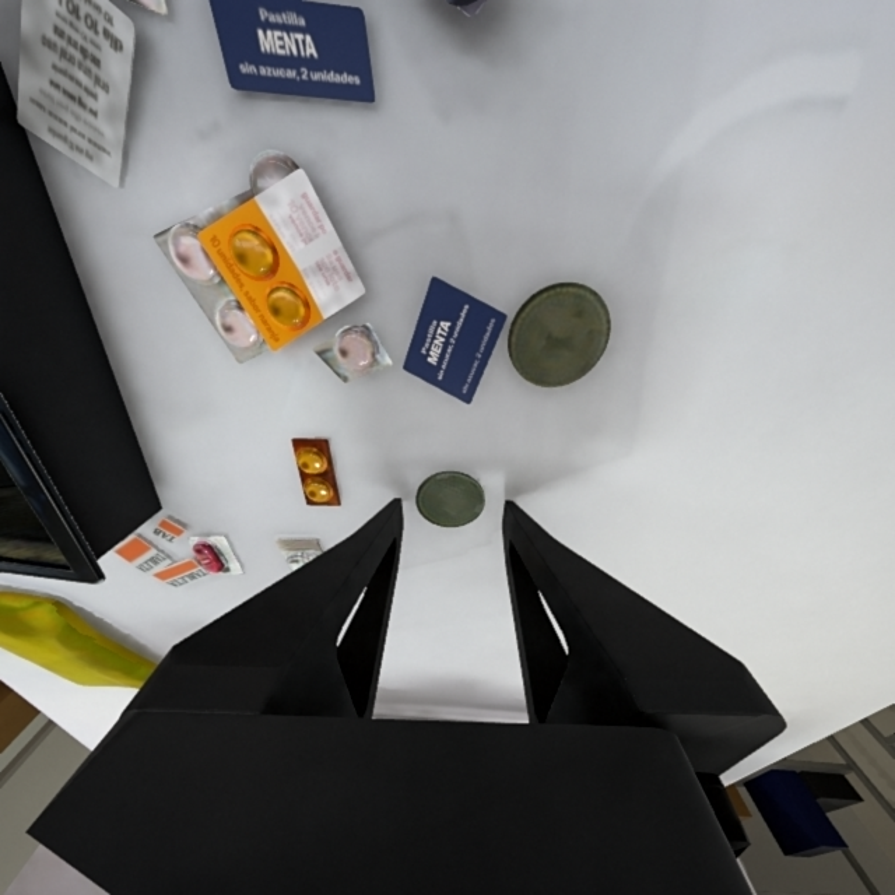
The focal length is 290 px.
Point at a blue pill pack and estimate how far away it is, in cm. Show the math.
Position in the image: (340, 70)
Opposite edges: (218, 40), (370, 54)
Apparent size = √((370 − 218)² + (54 − 40)²) = 153 px
Real size ≈ 3.2 cm
Depth = focal length × real size ÷ apparent size = 290 × 3.2 ÷ 153 = 6.1 cm
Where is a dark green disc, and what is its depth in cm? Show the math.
Position in the image: (438, 504)
Opposite edges: (415, 499), (485, 499)
Apparent size = 485 − 415 = 70 px
Real size ≈ 2.9 cm
Depth = focal length × real size ÷ apparent size = 290 × 2.9 ÷ 70 = 12.0 cm
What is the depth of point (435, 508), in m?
0.124
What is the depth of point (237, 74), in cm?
6.4
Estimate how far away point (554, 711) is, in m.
0.064
